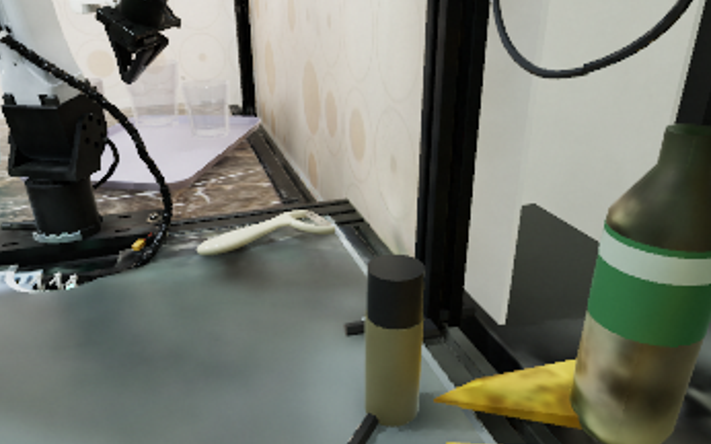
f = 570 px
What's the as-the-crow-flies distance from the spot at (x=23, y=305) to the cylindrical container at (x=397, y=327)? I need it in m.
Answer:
0.353 m.
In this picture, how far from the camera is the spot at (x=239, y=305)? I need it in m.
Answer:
0.476 m.
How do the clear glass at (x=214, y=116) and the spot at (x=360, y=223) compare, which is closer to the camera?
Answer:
The spot at (x=360, y=223).
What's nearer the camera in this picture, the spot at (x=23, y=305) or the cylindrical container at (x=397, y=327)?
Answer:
The cylindrical container at (x=397, y=327).
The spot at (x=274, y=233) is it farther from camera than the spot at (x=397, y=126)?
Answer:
Yep.
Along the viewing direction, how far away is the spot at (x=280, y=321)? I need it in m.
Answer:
0.453 m.
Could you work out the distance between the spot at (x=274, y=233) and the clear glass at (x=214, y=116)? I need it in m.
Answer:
0.432 m.
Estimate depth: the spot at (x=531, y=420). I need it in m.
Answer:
0.358 m.
